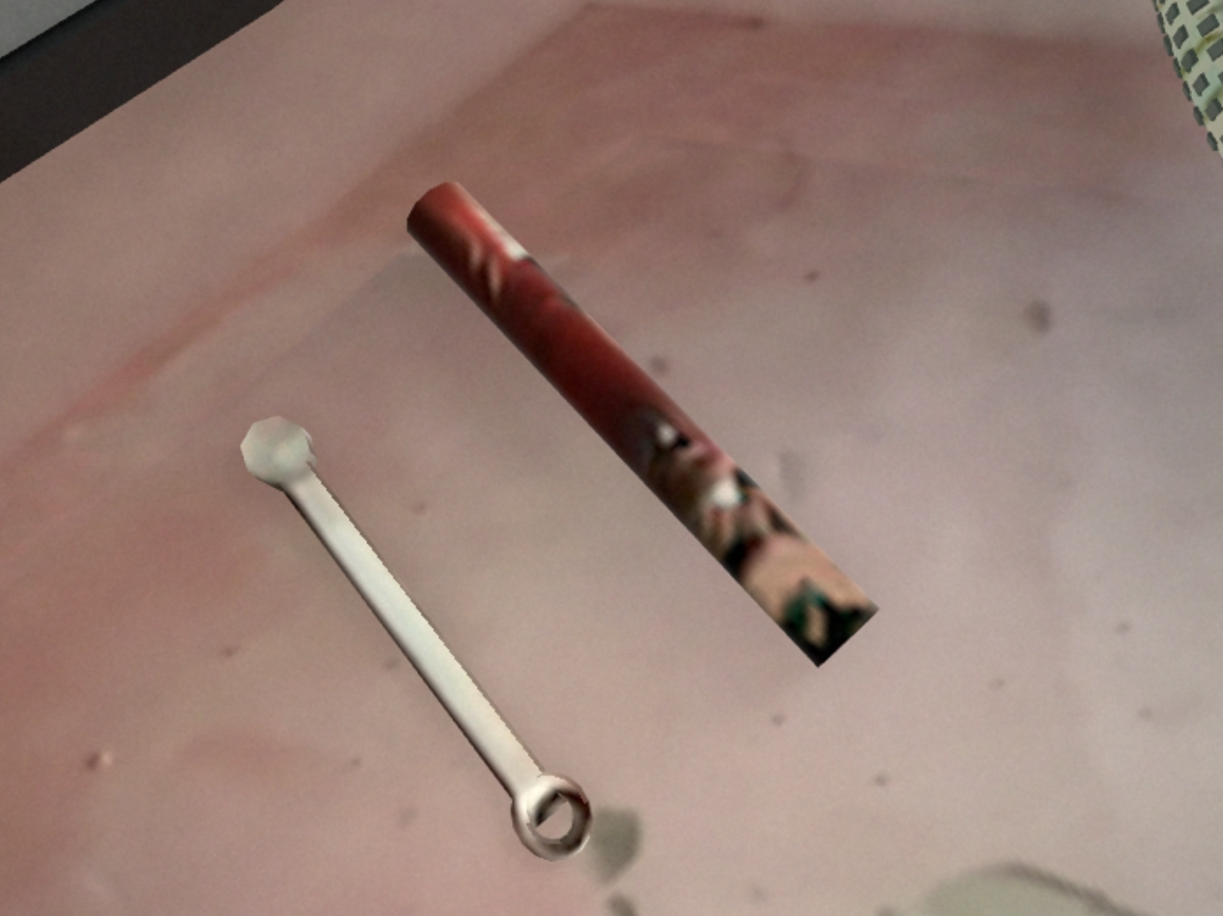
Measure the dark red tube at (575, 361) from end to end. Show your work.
True size ≈ 23.2 cm
Endpoints: (417, 201), (849, 638)
Apparent size = √((849 - 417)² + (638 - 201)²) = 614 px
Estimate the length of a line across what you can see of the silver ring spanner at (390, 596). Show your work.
True size ≈ 19.5 cm
Endpoints: (261, 421), (578, 852)
Apparent size = √((578 - 261)² + (852 - 421)²) = 535 px
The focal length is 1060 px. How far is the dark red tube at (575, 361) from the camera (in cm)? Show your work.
Depth = focal length · true size / apparent size = 1060 · 23.2 / 614 = 40.1 cm
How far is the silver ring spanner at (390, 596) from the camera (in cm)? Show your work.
Depth = focal length · true size / apparent size = 1060 · 19.5 / 535 = 38.6 cm
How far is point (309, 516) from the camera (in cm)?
39.6
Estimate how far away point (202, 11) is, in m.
0.422
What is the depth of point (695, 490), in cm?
37.2
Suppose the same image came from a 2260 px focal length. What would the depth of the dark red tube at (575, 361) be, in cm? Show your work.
Depth = focal length · true size / apparent size = 2260 · 23.2 / 614 = 85.4 cm
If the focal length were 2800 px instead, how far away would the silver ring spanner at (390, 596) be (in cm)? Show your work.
Depth = focal length · true size / apparent size = 2800 · 19.5 / 535 = 102.1 cm
